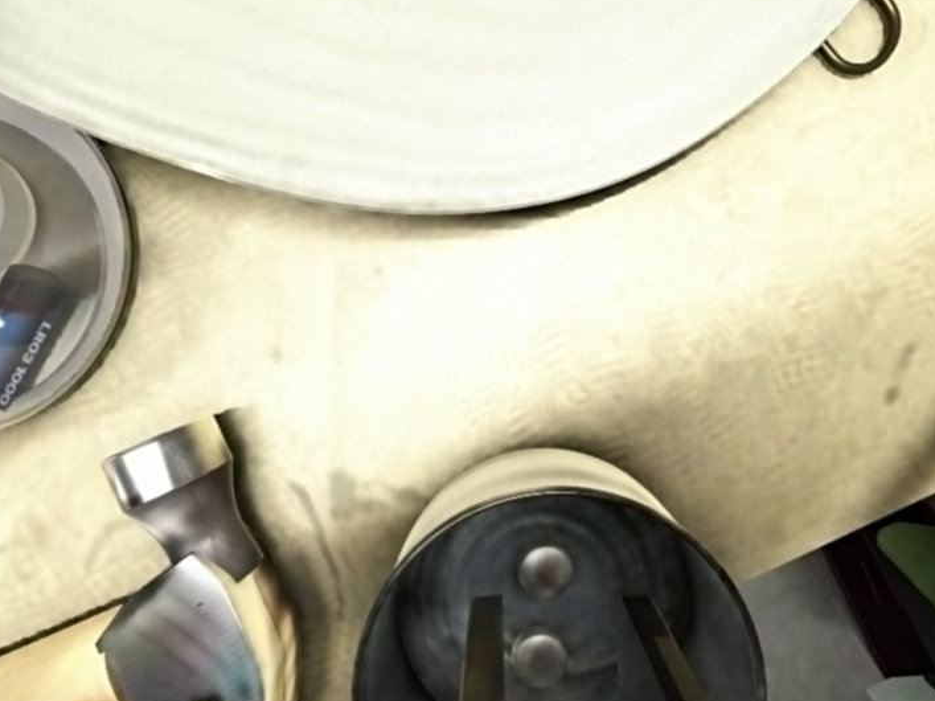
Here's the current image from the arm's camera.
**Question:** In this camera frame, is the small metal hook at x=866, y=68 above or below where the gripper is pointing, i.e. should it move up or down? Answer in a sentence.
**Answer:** For pointing at the small metal hook at x=866, y=68, the required shift in the wrist image is up.

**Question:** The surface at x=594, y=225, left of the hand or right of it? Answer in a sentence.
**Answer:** Aligning the TCP with the surface at x=594, y=225 requires a shift to the right.

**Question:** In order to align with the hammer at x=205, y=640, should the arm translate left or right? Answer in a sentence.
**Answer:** Compared with the jaws, the hammer at x=205, y=640 is off to the left.

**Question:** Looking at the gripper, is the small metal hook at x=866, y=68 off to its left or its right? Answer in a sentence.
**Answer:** The small metal hook at x=866, y=68 lies to the gripper's right.

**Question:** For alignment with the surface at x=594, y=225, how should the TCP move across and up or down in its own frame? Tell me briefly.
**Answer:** Shift 0.016 m right and 0.088 m up.

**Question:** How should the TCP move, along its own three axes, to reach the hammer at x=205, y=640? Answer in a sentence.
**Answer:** It's 0.082 m left, 0.015 m down and 0.020 m forward in the gripper's frame.

